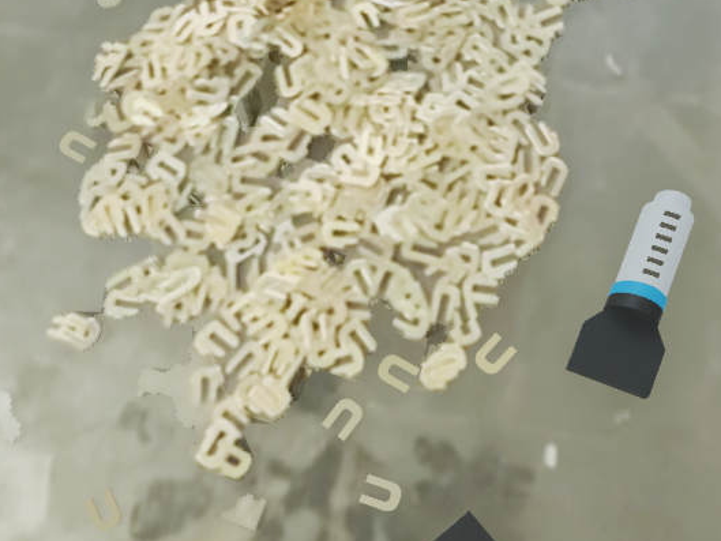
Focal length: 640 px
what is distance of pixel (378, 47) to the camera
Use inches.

8.4 in

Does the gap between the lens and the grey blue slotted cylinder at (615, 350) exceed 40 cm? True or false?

False

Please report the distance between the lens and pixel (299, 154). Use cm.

20.4 cm

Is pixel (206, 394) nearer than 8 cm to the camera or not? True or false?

False

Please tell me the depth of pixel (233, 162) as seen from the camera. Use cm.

20.7 cm

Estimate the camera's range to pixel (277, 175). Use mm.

205 mm

